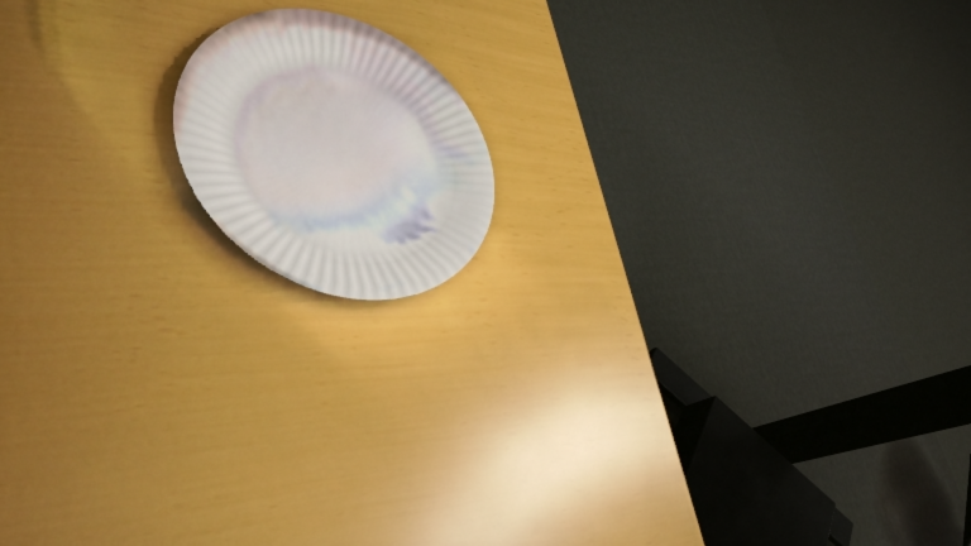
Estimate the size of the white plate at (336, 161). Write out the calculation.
Physical size ≈ 22.7 cm
Edges: (213, 34), (454, 275)
Size in pixels = √((454 - 213)² + (275 - 34)²) = 341 px
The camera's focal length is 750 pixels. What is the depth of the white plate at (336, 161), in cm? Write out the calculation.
Depth = focal length · physical size / size in pixels = 750 · 22.7 / 341 = 49.9 cm
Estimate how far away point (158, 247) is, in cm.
43.9
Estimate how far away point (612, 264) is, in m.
0.62
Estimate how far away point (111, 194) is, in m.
0.44
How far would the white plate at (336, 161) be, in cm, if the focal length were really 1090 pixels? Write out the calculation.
Depth = focal length · physical size / size in pixels = 1090 · 22.7 / 341 = 72.6 cm
